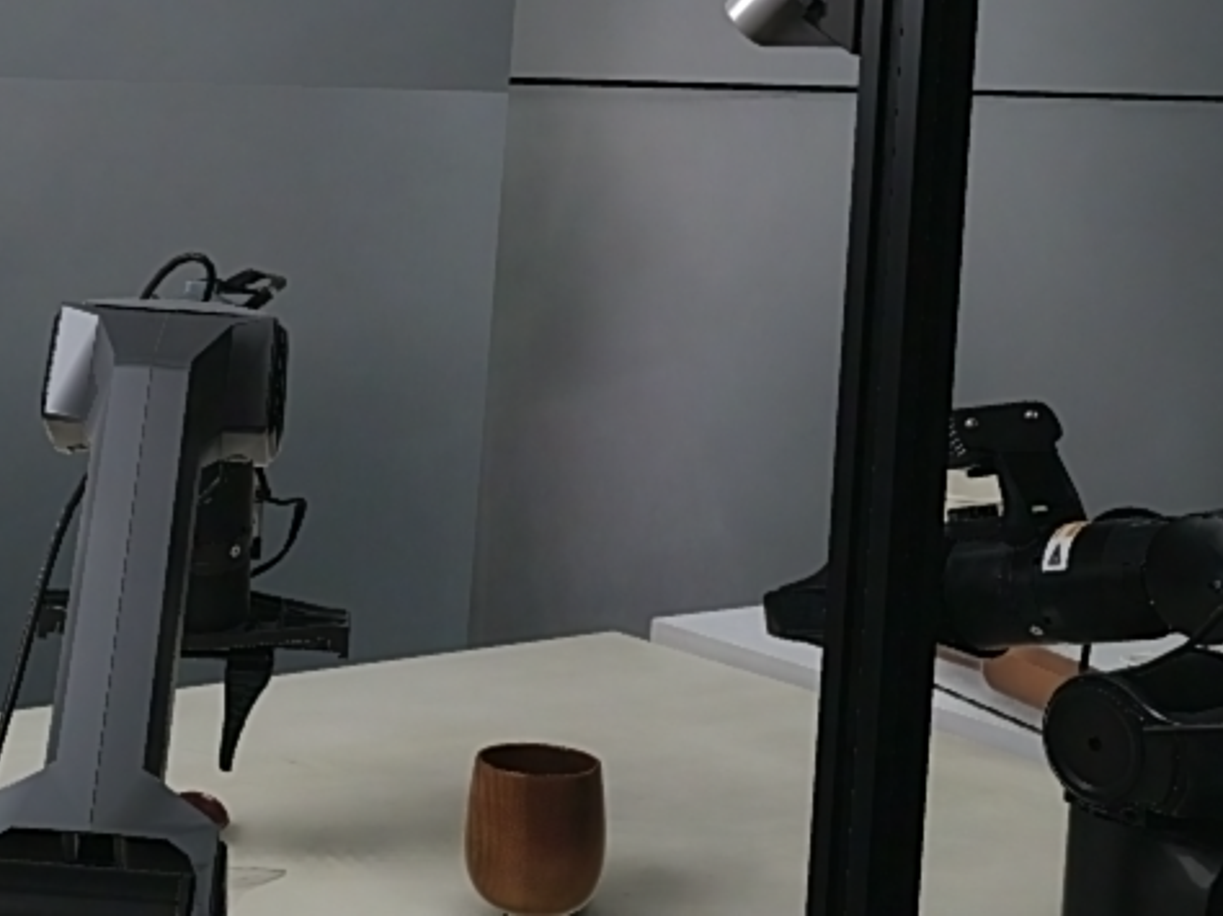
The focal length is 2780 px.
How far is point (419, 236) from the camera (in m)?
2.28
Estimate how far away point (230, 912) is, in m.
1.43
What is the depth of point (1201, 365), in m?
3.13
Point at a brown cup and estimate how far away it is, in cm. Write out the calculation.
Location: (550, 801)
Edge pixels: (464, 829), (606, 829)
Span in pixels = 606 - 464 = 142 px
True span ≈ 7.3 cm
Depth = focal length · true span / span in pixels = 2780 · 7.3 / 142 = 142.9 cm
